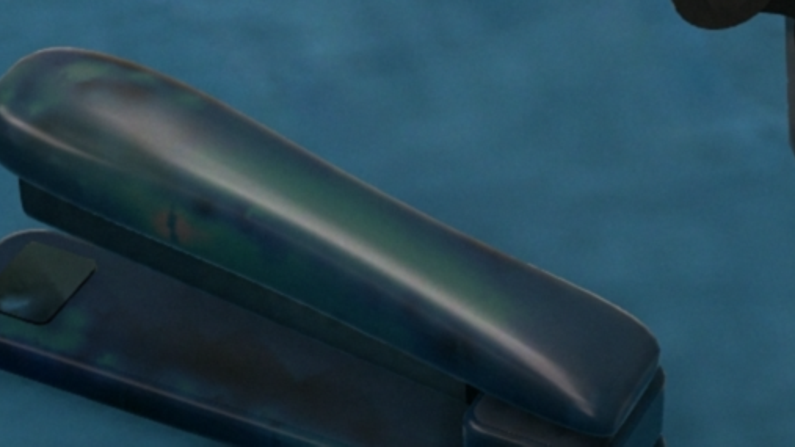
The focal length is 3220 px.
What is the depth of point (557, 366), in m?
0.486
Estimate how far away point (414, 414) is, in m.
0.514
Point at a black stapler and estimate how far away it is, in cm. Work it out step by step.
Location: (272, 303)
Opposite edges: (20, 200), (664, 417)
Apparent span = √((664 - 20)² + (417 - 200)²) = 680 px
Physical span ≈ 11.1 cm
Depth = focal length × physical span / apparent span = 3220 × 11.1 / 680 = 52.6 cm
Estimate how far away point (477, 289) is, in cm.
49.3
